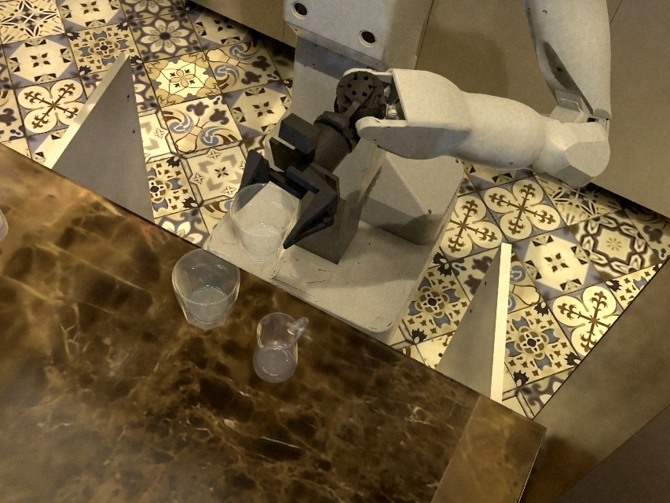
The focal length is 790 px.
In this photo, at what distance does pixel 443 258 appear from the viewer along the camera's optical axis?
89.48 inches

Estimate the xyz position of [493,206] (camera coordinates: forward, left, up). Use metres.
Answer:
(2.397, -0.480, 0.137)

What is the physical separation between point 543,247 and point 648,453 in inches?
70.70

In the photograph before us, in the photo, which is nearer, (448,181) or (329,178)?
(329,178)

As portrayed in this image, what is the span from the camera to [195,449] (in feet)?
2.958

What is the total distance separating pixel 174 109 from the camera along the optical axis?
247.7 cm

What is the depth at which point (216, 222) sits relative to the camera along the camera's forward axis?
226.1cm

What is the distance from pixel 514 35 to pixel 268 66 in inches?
34.18

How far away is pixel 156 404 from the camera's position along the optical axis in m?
0.926

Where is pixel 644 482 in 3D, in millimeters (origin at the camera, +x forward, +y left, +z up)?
(598, -234, -175)

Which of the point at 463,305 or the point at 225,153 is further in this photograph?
the point at 225,153

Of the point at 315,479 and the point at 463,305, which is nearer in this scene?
the point at 315,479

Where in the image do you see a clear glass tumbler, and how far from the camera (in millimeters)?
[272,217], 1006 millimeters

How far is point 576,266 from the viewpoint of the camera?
7.572 ft

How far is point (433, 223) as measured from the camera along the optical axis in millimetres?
1904

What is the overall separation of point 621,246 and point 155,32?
165.2cm

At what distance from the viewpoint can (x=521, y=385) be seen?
207.9 centimetres

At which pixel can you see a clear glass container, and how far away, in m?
[276, 364], 0.914 m

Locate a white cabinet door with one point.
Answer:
[469,356]

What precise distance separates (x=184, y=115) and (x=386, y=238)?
86.5 centimetres
